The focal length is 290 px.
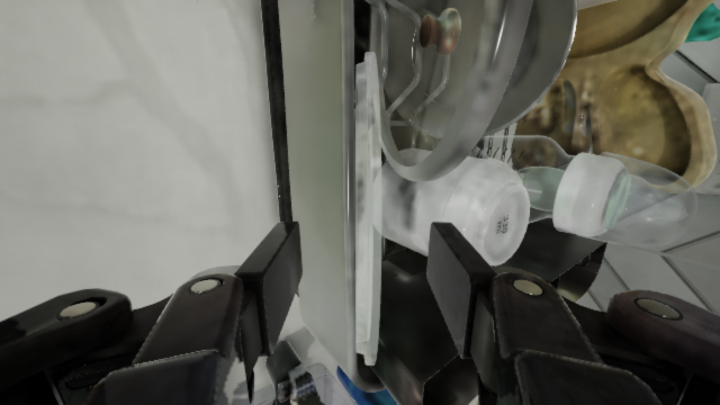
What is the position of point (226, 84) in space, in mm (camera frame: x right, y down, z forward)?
(-97, -85, 208)

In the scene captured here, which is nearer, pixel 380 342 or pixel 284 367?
pixel 380 342

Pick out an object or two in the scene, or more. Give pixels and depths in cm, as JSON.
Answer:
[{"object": "clear round lid", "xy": [368, 106], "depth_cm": 9.4}]

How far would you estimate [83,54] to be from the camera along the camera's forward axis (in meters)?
0.163

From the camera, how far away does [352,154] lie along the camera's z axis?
0.129 metres

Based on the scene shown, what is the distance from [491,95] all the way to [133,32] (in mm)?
207

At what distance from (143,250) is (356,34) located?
0.238m

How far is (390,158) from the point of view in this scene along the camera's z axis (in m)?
0.186

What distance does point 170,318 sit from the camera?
0.044m

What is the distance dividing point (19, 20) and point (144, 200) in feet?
0.351

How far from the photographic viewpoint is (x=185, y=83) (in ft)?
0.634

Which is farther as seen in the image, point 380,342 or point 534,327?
point 380,342

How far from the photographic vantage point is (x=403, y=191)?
0.658ft

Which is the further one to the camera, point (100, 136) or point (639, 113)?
point (639, 113)

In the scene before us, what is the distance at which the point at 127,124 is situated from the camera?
0.180 metres

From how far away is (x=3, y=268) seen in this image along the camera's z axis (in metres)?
0.162

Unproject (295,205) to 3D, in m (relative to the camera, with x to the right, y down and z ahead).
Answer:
(-0.041, 0.002, 0.181)

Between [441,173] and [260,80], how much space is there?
6.50 inches
